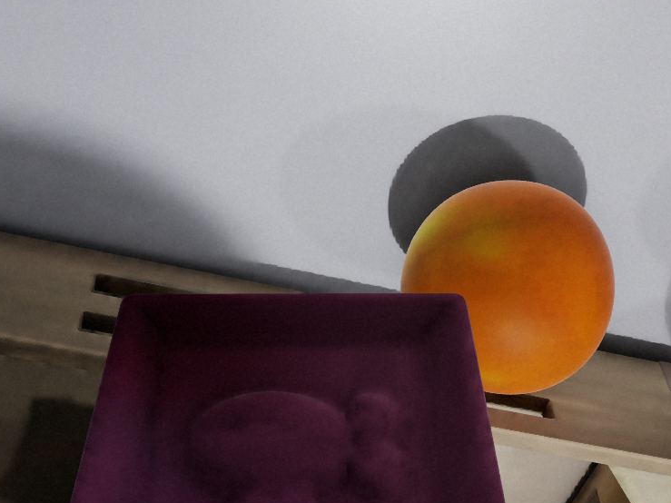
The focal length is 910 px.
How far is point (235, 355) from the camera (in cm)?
13.6
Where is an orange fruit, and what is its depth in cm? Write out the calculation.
Location: (539, 275)
Edge pixels: (448, 198), (586, 361)
Size in the image = sqrt((586 - 448)**2 + (361 - 198)**2) = 214 px
True size ~ 6.7 cm
Distance = focal length * true size / size in the image = 910 * 6.7 / 214 = 28.5 cm
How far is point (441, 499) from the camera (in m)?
0.115
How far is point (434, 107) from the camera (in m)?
0.307
